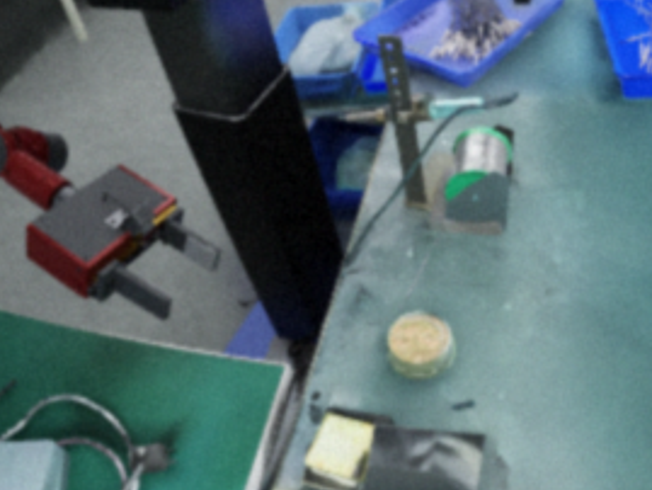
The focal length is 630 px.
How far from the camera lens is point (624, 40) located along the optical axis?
977mm

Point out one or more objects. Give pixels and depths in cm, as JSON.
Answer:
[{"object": "yellow sponge", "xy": [347, 447], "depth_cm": 60.7}, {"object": "spool holder", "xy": [490, 190], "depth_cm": 72.0}]

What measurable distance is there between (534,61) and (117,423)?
0.841 metres

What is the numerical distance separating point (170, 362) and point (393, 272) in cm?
28.9

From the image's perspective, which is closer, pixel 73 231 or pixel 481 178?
pixel 73 231

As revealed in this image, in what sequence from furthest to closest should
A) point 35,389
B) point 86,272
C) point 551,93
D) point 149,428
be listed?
point 551,93
point 35,389
point 149,428
point 86,272

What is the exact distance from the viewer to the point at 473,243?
0.770 meters

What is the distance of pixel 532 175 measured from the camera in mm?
823

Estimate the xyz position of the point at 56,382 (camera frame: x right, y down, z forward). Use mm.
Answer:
(-336, 183, 739)

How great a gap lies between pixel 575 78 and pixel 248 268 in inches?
30.29

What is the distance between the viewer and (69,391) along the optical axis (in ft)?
2.382

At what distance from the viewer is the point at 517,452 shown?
1.916 feet

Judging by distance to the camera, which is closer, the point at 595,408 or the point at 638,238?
the point at 595,408

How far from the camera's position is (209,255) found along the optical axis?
2.111ft

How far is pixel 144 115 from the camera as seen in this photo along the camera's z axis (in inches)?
99.37

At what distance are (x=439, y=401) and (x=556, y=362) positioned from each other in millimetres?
130

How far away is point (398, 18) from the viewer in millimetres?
1140

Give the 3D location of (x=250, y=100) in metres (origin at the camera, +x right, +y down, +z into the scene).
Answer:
(-0.123, -0.232, 0.996)
